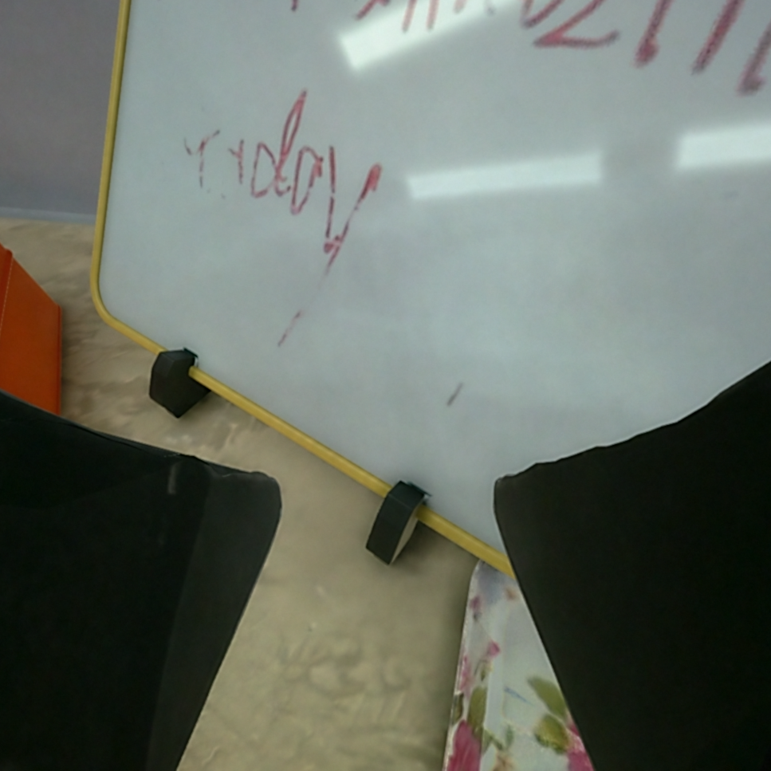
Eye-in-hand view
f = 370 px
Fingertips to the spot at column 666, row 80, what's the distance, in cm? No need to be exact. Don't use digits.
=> Fourteen centimetres.
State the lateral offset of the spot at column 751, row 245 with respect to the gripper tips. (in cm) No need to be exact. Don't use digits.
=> Ten centimetres to the right.
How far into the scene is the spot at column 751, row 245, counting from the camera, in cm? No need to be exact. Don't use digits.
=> Eleven centimetres.
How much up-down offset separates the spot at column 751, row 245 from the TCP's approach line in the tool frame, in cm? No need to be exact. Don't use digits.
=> Five centimetres up.
